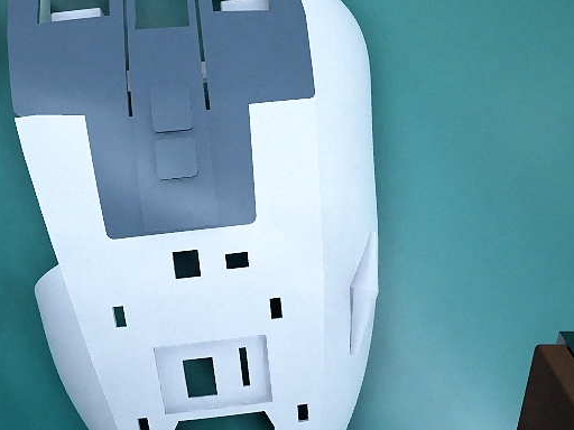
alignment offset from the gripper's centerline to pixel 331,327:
19 mm to the right, then 13 mm down
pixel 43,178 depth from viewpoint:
117 mm
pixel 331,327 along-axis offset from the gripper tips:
32 mm
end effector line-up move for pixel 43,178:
26 mm to the left, then 12 mm up
